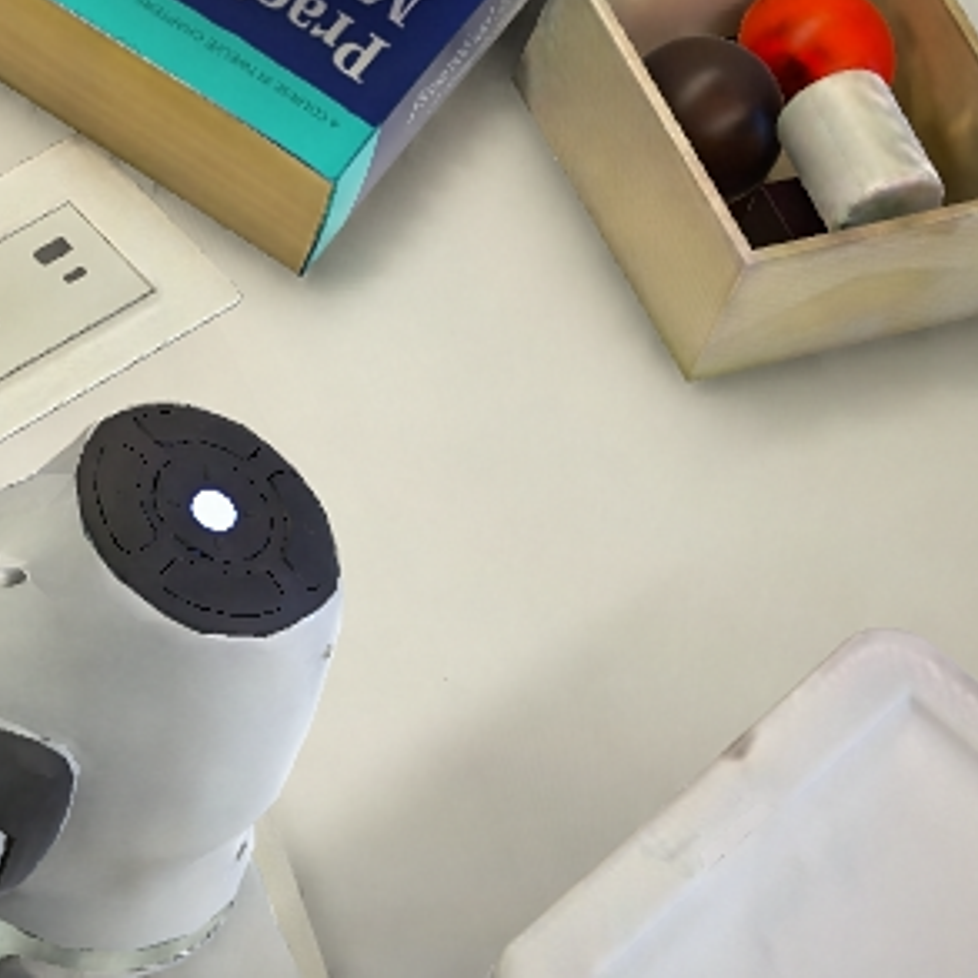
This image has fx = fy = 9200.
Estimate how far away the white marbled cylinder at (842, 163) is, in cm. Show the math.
True size: about 3.6 cm
Edges: (805, 184), (908, 127)
Size in pixels = sqrt((908 - 805)^2 + (184 - 127)^2) = 118 px
Depth = focal length * true size / size in pixels = 9200 * 3.6 / 118 = 280.7 cm
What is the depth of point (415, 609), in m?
2.746
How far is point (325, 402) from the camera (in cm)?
278.7
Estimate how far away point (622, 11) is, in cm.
287.9
